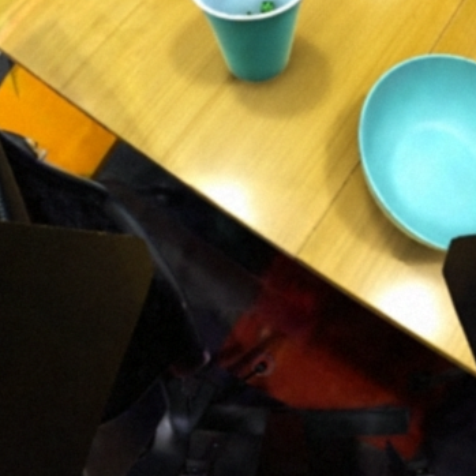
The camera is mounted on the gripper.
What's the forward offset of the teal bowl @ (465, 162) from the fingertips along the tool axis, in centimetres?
25.3 centimetres

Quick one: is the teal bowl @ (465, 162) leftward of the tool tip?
no

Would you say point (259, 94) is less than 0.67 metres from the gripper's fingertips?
yes

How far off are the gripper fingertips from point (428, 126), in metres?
0.321 metres

